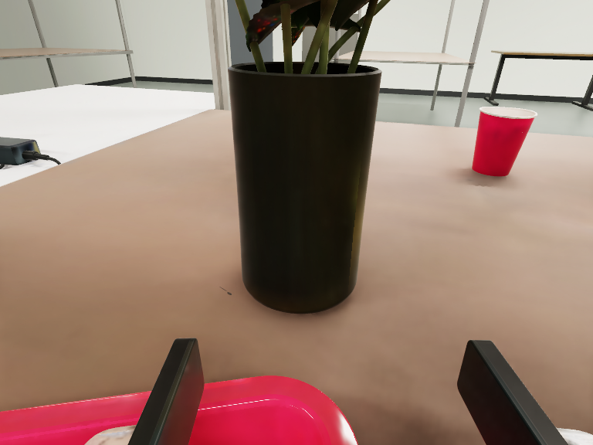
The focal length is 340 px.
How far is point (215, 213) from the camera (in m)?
0.39
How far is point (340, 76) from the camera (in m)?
0.17
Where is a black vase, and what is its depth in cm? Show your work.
Pixel: (308, 240)
Edge pixels: (237, 187), (366, 187)
Apparent span = 366 - 237 = 129 px
Physical span ≈ 8.5 cm
Depth = focal length · physical span / apparent span = 340 · 8.5 / 129 = 22.4 cm
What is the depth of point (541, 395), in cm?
19.7
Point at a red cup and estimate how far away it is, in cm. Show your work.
Pixel: (494, 143)
Edge pixels: (499, 176), (509, 107)
Apparent span = √((509 - 499)² + (176 - 107)²) = 70 px
Physical span ≈ 10.6 cm
Depth = focal length · physical span / apparent span = 340 · 10.6 / 70 = 51.5 cm
